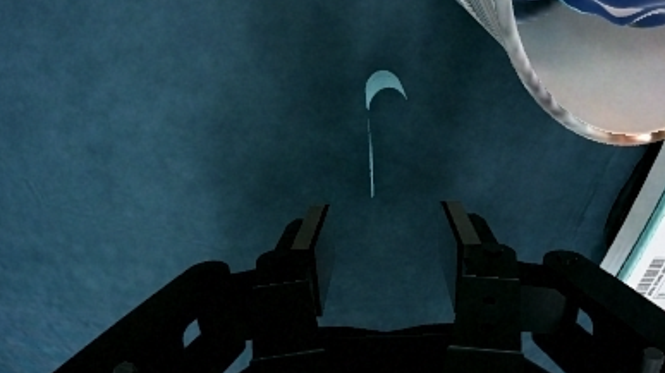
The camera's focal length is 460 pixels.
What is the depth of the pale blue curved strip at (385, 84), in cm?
15.8
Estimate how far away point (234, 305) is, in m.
0.108
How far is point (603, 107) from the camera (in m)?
0.102
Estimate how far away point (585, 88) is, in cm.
11.0
